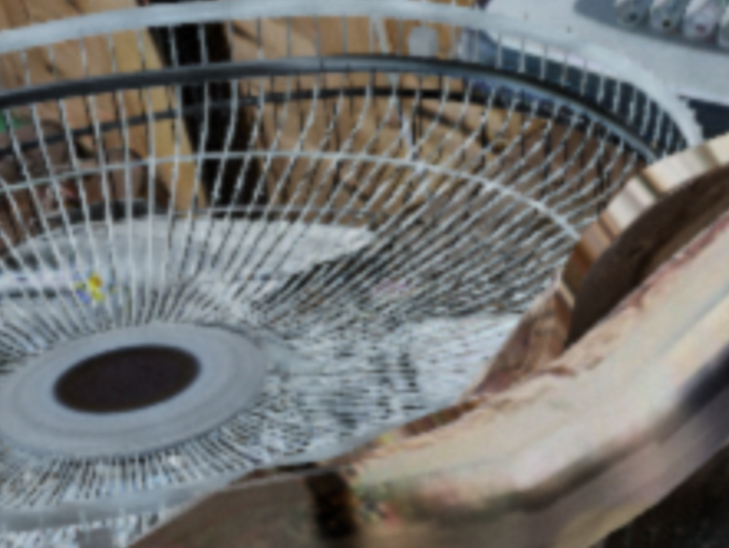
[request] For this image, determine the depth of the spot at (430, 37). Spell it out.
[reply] One hundred seventy-three centimetres.
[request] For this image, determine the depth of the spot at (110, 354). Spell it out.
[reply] One hundred sixty centimetres.
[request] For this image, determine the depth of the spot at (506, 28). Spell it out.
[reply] One hundred seventy centimetres.
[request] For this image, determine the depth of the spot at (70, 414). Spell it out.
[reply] One hundred fifty-six centimetres.
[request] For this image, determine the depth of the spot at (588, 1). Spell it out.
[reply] One hundred eighty-seven centimetres.
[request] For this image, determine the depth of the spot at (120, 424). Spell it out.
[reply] One hundred fifty-four centimetres.
